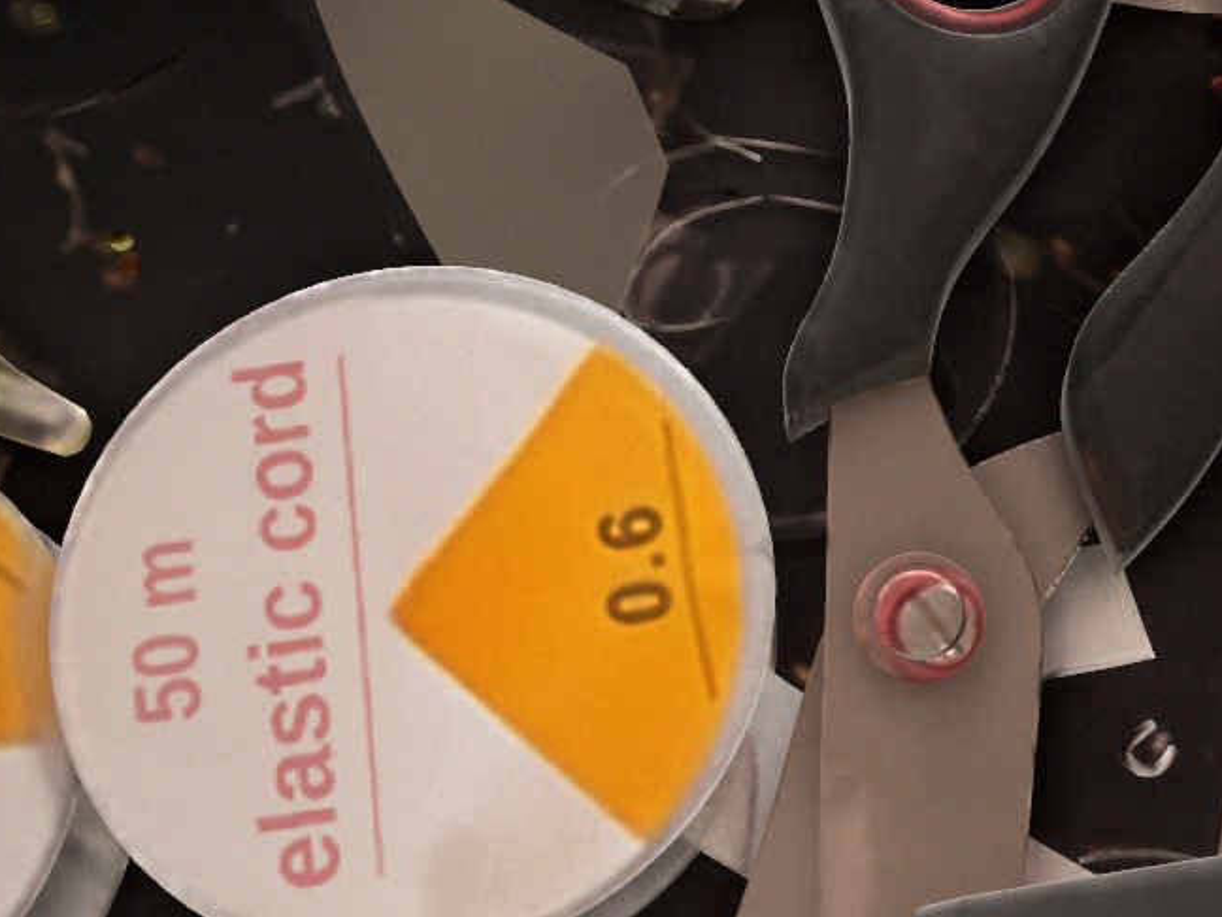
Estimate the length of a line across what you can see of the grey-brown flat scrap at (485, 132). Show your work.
Real span: about 2.6 cm
Opposite edges: (394, 178), (622, 64)
Apparent span = sqrt((622 - 394)^2 + (178 - 64)^2) = 255 px
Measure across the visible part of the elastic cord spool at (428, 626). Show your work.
Real span: about 6.4 cm
Opposite edges: (83, 491), (737, 748)
Apparent span = sqrt((737 - 83)^2 + (748 - 491)^2) = 703 px
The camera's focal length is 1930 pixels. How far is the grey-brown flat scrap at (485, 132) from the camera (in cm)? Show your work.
Distance from the camera = focal length * real span / apparent span = 1930 * 2.6 / 255 = 19.7 cm
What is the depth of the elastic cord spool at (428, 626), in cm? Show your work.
Distance from the camera = focal length * real span / apparent span = 1930 * 6.4 / 703 = 17.6 cm
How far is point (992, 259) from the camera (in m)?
0.195
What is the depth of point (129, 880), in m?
0.179
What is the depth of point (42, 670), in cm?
17.4
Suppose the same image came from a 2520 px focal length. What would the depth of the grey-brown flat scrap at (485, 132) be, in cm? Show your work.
Distance from the camera = focal length * real span / apparent span = 2520 * 2.6 / 255 = 25.7 cm
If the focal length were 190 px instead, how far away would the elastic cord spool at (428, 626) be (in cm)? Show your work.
Distance from the camera = focal length * real span / apparent span = 190 * 6.4 / 703 = 1.7 cm
